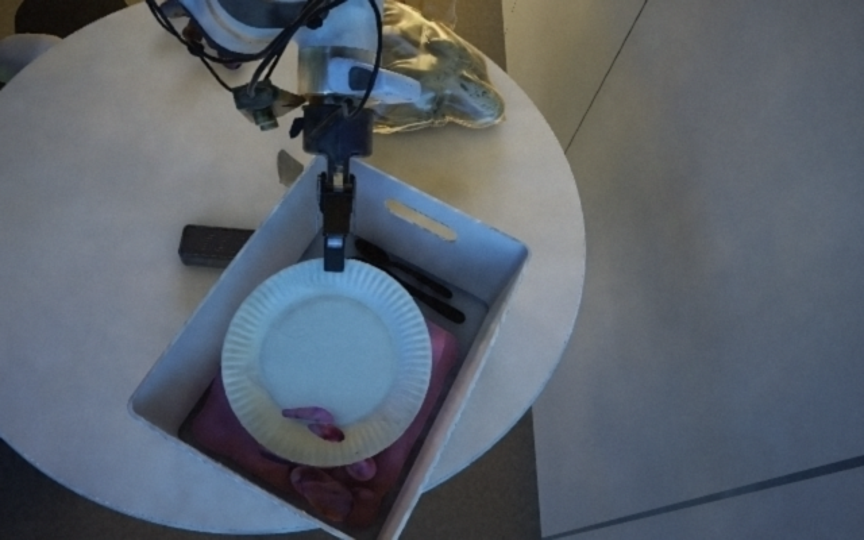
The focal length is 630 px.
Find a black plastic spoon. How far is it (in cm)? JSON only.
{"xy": [363, 246], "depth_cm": 89.1}
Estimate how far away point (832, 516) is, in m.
0.754
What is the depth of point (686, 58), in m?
1.166
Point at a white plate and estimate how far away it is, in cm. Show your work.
Position in the image: (363, 339)
Opposite edges: (252, 437), (402, 287)
Span in pixels = sqrt((402 - 252)^2 + (437 - 287)^2) = 212 px
Physical span ≈ 22.3 cm
Depth = focal length * physical span / span in pixels = 630 * 22.3 / 212 = 66.3 cm
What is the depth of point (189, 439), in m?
0.746
